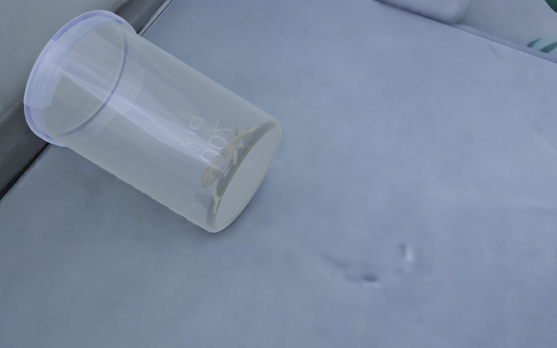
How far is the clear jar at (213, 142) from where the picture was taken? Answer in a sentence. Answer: I'd say 32.9 cm.
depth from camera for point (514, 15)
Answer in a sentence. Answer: The camera is 73.3 cm from point (514, 15).
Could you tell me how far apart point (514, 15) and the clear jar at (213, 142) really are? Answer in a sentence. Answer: I get 56.3 cm.
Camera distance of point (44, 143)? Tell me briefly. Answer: Close to 41.1 cm.
